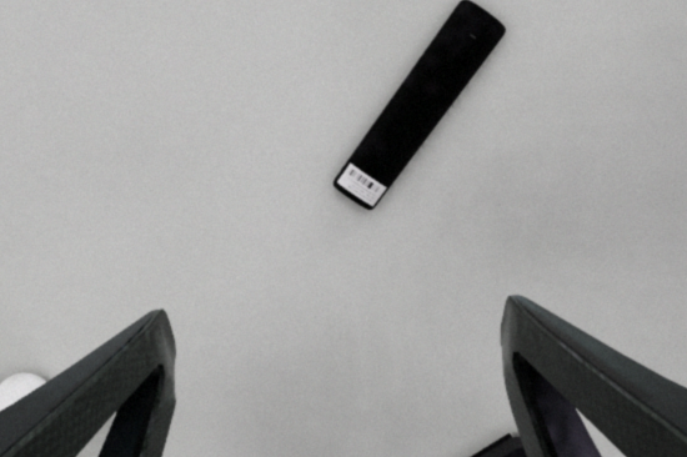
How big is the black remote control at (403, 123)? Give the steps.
True size ≈ 14.7 cm
Edges: (349, 198), (486, 11)
Apparent size = √((486 - 349)² + (198 - 11)²) = 232 px
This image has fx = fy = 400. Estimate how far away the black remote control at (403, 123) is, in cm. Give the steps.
Distance from the camera = focal length · true size / apparent size = 400 · 14.7 / 232 = 25.3 cm
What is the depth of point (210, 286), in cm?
31.9
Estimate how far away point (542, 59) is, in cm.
26.5
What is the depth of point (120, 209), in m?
0.308
